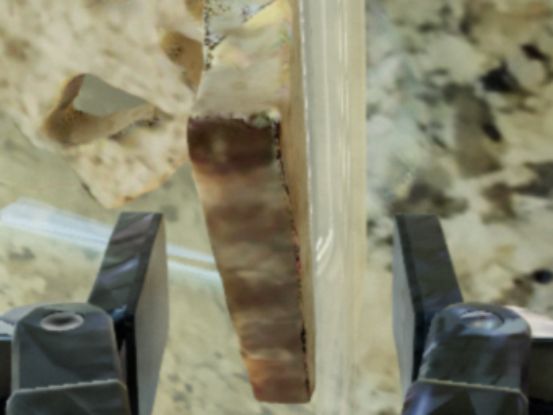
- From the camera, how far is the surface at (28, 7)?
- about 10.6 inches
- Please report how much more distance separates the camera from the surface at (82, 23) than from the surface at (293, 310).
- about 3.3 inches
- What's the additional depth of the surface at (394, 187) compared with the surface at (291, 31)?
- about 4.2 inches
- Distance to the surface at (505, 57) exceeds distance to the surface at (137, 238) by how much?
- about 3.2 inches
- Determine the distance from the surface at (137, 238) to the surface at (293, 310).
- about 1.1 inches
